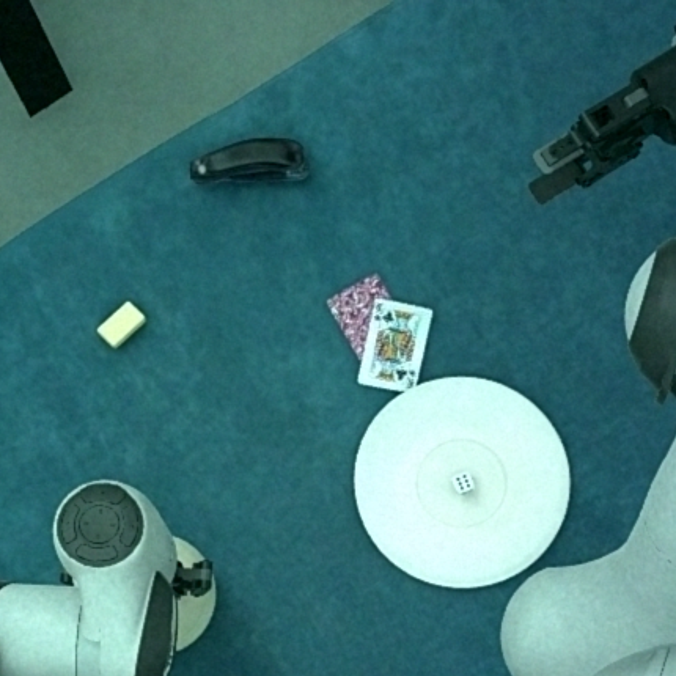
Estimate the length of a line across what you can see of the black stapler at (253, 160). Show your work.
Actual span ≈ 11.5 cm
Edges: (190, 163), (306, 158)
Apparent span = √((306 − 190)² + (163 − 158)²) = 116 px
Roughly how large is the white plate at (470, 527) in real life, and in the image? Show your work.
Actual span ≈ 20.2 cm
Edges: (355, 482), (569, 482)
Apparent span = 569 − 355 = 214 px
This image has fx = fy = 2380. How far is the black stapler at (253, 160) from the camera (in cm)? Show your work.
Depth = focal length × actual span ÷ apparent span = 2380 × 11.5 ÷ 116 = 235.9 cm
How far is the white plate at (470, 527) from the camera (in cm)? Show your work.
Depth = focal length × actual span ÷ apparent span = 2380 × 20.2 ÷ 214 = 224.7 cm
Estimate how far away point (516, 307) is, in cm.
230.6
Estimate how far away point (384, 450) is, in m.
2.283
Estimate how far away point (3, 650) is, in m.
1.874
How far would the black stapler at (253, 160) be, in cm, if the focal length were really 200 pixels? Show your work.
Depth = focal length × actual span ÷ apparent span = 200 × 11.5 ÷ 116 = 19.8 cm
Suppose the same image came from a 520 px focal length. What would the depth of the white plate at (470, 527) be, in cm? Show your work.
Depth = focal length × actual span ÷ apparent span = 520 × 20.2 ÷ 214 = 49.1 cm
